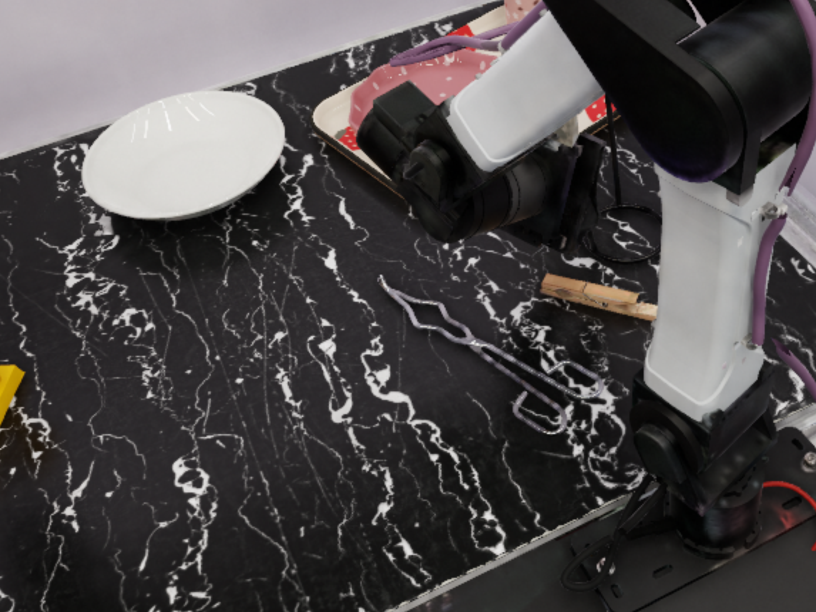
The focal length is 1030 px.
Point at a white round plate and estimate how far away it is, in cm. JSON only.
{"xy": [158, 161], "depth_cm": 111.9}
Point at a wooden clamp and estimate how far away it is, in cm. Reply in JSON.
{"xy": [620, 299], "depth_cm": 90.7}
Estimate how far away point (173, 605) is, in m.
0.741
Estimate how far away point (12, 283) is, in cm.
100.3
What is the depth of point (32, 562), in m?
0.775
